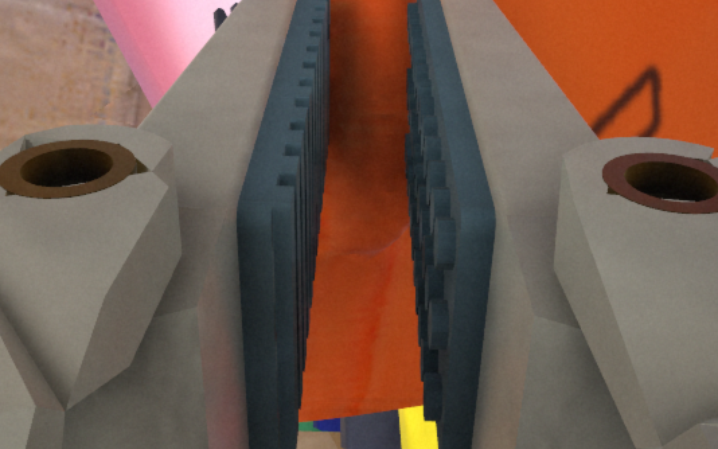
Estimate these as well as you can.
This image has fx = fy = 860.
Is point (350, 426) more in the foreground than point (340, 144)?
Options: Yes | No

No

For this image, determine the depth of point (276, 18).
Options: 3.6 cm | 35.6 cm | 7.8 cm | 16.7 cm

7.8 cm

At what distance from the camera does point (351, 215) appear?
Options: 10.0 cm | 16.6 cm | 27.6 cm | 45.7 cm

10.0 cm

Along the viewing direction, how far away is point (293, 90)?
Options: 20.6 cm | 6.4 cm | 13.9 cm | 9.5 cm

6.4 cm

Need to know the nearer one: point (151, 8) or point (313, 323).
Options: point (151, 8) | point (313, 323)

point (313, 323)

